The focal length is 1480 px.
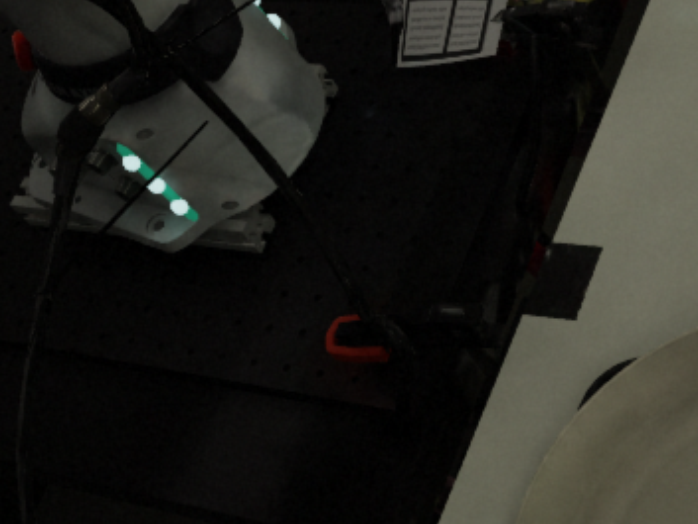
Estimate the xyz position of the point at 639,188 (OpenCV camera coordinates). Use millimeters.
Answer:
(170, -43, 863)

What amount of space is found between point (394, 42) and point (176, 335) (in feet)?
0.819

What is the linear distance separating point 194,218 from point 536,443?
0.277 m

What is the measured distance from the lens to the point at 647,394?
74.2 centimetres

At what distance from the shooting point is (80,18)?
83.3 cm

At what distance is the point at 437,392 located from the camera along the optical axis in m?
0.875

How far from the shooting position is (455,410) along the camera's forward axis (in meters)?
0.868

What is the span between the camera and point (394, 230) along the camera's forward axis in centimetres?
94.1

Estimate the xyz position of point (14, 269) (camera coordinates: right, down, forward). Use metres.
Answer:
(-0.238, 0.006, 1.076)

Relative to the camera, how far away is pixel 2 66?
47.91 inches

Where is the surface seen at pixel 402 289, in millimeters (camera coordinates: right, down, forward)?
(33, 17, 912)

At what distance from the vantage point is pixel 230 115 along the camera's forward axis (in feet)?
2.700

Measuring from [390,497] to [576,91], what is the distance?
0.296 metres

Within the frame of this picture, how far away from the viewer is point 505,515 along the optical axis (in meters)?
0.784

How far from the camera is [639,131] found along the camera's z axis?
88.6 centimetres
